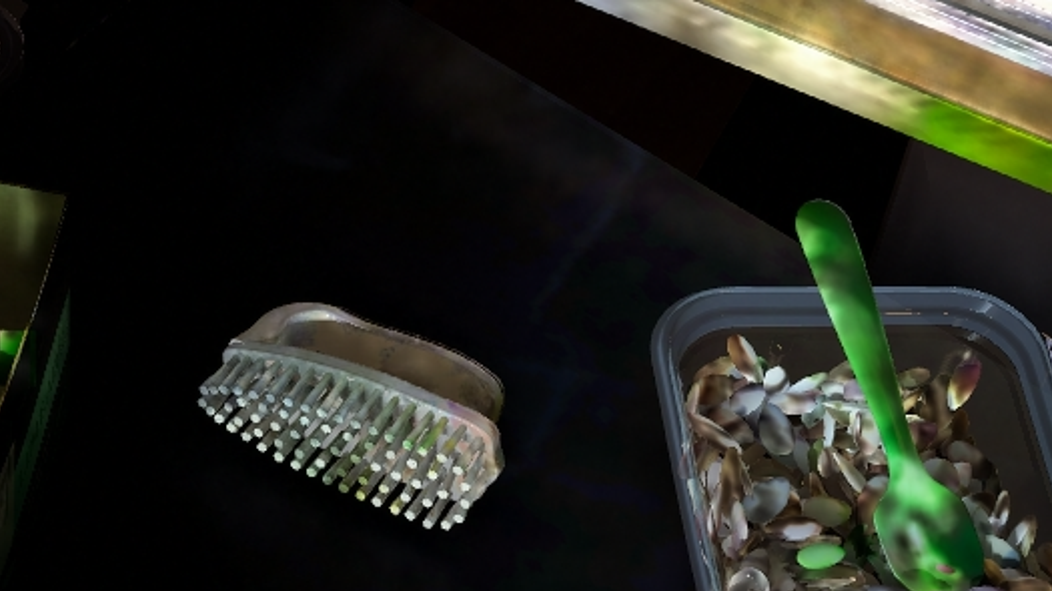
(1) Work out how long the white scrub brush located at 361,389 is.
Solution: close to 4.1 inches
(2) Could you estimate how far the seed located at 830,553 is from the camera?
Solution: The depth is 36.7 inches.
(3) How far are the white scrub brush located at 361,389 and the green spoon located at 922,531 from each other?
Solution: 7.8 inches
